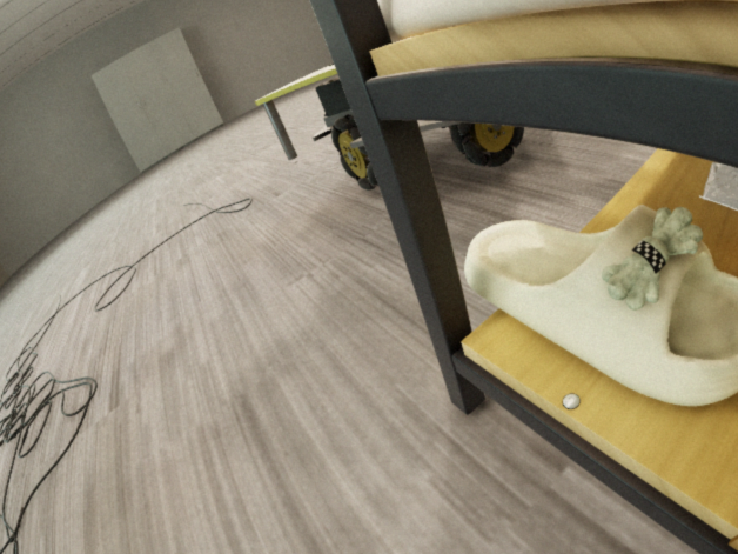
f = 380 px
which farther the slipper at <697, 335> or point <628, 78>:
The slipper at <697, 335>.
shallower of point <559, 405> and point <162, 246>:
Point <559, 405>.
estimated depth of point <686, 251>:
15.5cm.
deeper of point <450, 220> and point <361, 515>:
Point <450, 220>.
